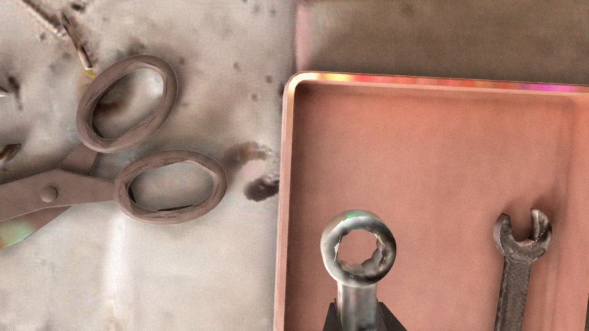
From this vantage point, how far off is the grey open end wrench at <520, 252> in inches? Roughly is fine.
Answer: 7 inches
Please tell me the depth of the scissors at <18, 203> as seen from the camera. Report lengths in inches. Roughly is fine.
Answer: 6 inches
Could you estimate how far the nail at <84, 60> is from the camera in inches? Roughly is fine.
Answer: 6 inches
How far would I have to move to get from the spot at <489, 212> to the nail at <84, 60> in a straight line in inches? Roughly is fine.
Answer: 6 inches
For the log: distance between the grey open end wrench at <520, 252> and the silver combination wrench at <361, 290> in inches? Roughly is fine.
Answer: 4 inches
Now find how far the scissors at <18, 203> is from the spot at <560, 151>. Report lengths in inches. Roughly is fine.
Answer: 8 inches
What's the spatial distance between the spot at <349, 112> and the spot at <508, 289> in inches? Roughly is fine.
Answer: 4 inches
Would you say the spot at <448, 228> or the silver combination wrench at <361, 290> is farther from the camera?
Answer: the spot at <448, 228>
